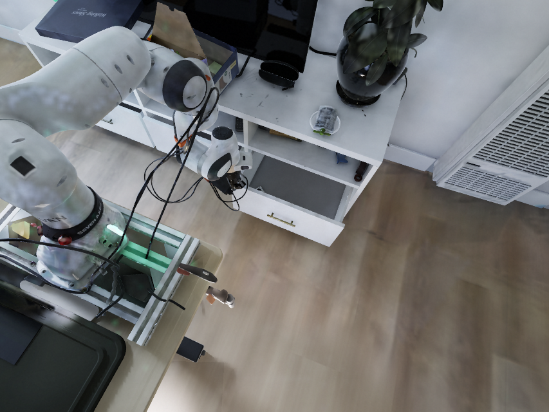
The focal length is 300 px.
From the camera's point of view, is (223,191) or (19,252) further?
(223,191)

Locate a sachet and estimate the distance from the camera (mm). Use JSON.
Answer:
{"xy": [324, 115], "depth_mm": 1154}

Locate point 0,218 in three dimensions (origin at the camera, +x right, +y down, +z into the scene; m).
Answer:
(-0.716, 0.033, 0.765)

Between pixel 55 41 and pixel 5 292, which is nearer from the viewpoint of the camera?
pixel 5 292

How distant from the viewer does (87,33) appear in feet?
3.610

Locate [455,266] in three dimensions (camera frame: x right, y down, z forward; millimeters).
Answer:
(927, 309, 1581)

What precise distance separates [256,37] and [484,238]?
5.032ft

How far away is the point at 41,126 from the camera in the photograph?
1.662 feet

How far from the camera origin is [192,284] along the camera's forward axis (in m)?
0.771

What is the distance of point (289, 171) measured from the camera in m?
1.619

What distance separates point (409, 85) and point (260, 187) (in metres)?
0.832

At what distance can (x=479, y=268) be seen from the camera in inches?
62.40

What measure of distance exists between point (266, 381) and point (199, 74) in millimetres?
1236

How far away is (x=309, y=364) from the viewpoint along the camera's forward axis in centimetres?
133.9

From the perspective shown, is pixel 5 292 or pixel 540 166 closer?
pixel 5 292

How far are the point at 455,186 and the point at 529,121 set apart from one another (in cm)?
49.4

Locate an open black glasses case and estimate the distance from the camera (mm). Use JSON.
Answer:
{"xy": [272, 74], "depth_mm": 1192}

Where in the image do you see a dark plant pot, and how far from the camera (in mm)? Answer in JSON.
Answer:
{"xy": [378, 48], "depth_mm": 909}

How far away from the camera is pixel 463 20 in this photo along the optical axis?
1105 millimetres

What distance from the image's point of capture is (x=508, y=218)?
172.2cm
